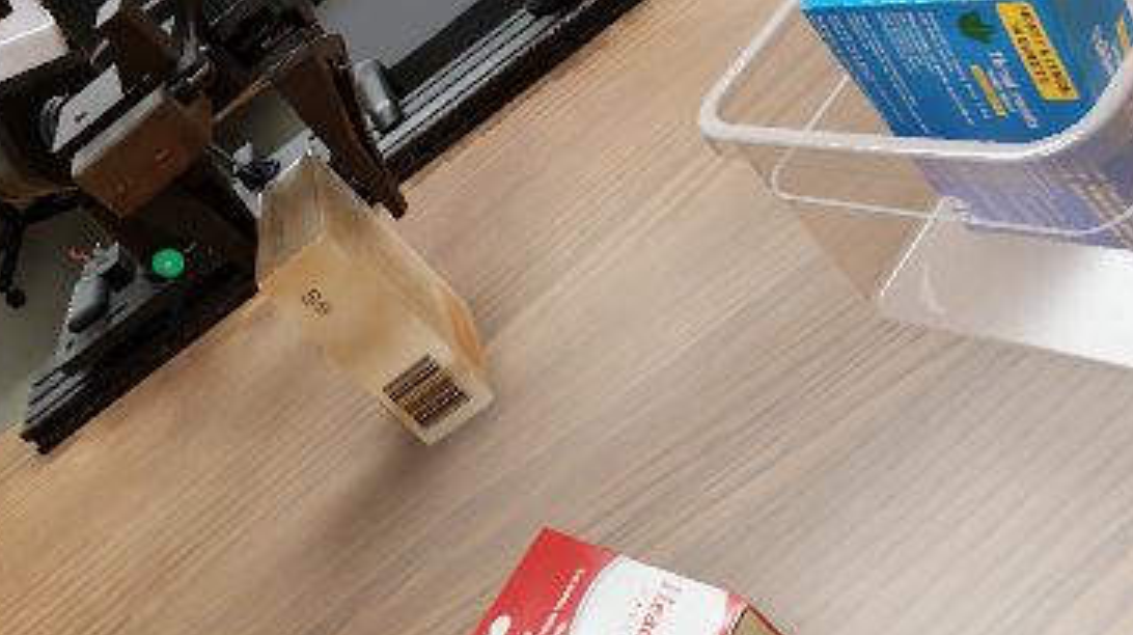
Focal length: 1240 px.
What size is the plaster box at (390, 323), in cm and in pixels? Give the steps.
Real size ≈ 12.9 cm
Edges: (260, 193), (479, 412)
Size in pixels = √((479 - 260)² + (412 - 193)²) = 310 px
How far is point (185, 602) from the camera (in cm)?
53.1
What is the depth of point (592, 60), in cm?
69.1
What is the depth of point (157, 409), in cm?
68.8
